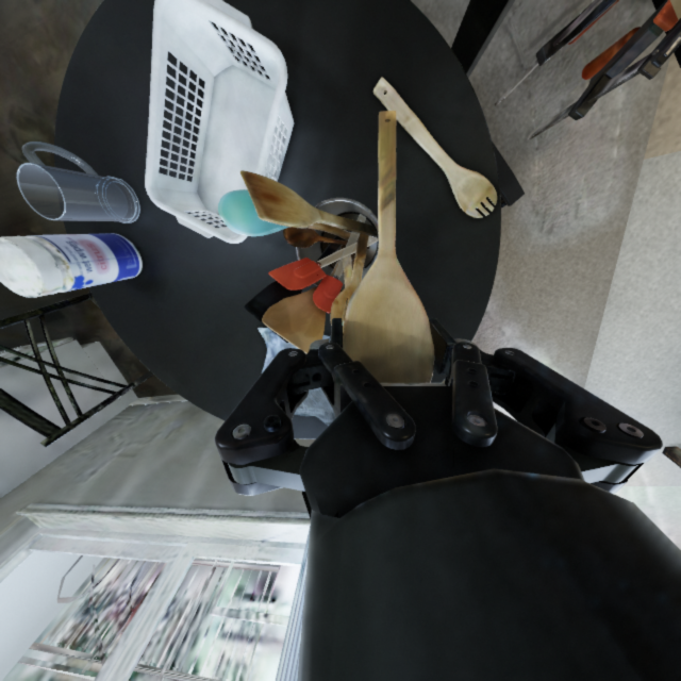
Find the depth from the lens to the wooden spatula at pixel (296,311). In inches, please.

approximately 14.1in

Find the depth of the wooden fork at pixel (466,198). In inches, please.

approximately 17.8in

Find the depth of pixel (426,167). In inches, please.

approximately 17.5in

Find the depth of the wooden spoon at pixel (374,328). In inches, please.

approximately 6.3in

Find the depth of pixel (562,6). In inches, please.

approximately 31.8in

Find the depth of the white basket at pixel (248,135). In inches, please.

approximately 18.1in

